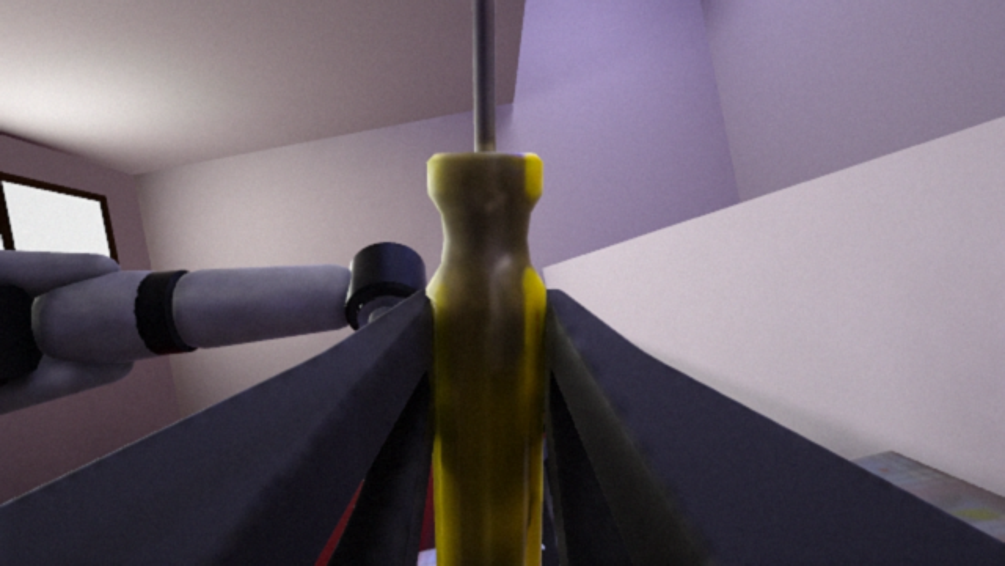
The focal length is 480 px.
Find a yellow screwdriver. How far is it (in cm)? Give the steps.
Position in the image: (489, 214)
Edges: (429, 283), (544, 283)
Size in the image = 544 − 429 = 115 px
Actual size ≈ 1.8 cm
Depth = focal length × actual size / size in the image = 480 × 1.8 / 115 = 7.5 cm
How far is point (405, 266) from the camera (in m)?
0.375
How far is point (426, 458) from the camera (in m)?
0.074
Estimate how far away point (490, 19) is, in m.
0.069
